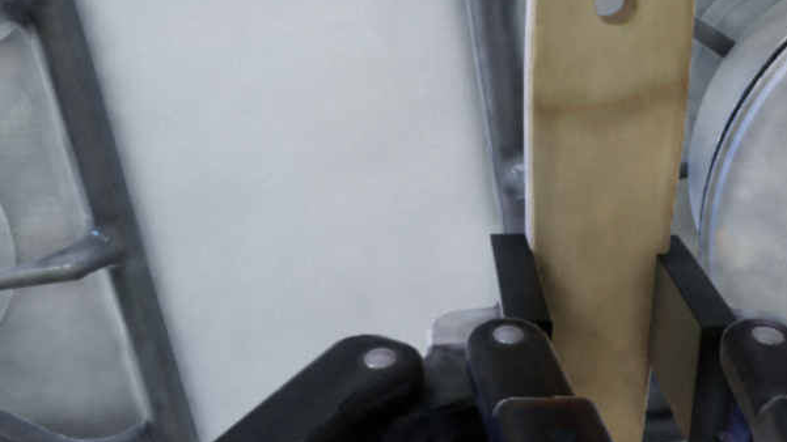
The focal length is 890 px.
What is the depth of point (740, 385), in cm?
11.8
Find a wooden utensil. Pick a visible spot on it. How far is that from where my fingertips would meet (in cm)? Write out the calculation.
Where the fingertips would meet: pixel (582, 279), depth ~ 17.3 cm
Wooden utensil: pixel (616, 105), depth ~ 15.2 cm
Ahead = object depth - fingertip depth = 15.2 - 17.3 = -2.1 cm
Right of the fingertips ~ 0.3 cm
Down from the fingertips ~ -3.3 cm
Total distance = sqrt(ahead**2 + right**2 + down**2) = sqrt((-2.1)**2 + 0.3**2 + (-3.3)**2) = 3.9 cm
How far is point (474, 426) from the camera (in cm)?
12.1
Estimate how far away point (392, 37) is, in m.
0.324
